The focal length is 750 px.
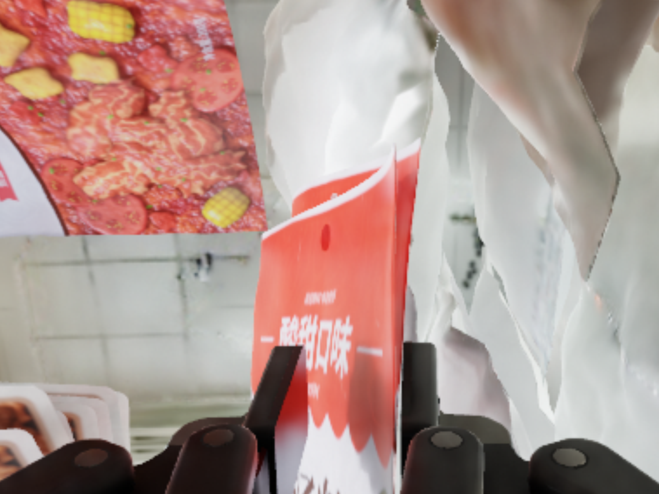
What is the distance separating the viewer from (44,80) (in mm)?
309

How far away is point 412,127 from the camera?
221 mm

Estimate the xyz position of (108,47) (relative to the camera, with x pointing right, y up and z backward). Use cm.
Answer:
(-8.4, 7.6, -29.3)

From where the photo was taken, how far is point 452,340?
8.52 inches

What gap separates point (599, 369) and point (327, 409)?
0.087 m

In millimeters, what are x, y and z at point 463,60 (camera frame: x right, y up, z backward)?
(21, 29, -116)

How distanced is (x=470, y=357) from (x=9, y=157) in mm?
238

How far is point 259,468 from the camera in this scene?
12.6 centimetres

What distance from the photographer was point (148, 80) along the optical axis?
1.015ft

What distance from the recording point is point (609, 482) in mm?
105

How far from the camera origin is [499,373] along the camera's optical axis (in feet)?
1.237

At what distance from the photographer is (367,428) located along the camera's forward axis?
156 mm

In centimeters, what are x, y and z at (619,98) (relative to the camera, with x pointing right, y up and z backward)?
(3.5, 1.8, -8.8)

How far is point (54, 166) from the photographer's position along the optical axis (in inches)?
13.89

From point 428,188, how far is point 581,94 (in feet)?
0.523
